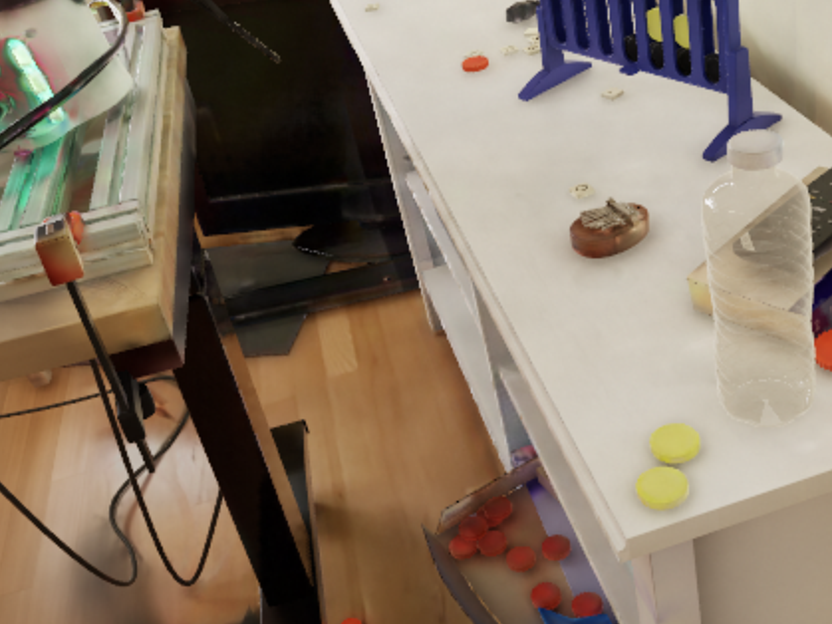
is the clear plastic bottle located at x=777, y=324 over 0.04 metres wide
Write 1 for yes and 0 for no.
1

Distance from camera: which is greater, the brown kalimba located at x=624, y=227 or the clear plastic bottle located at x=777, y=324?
the brown kalimba

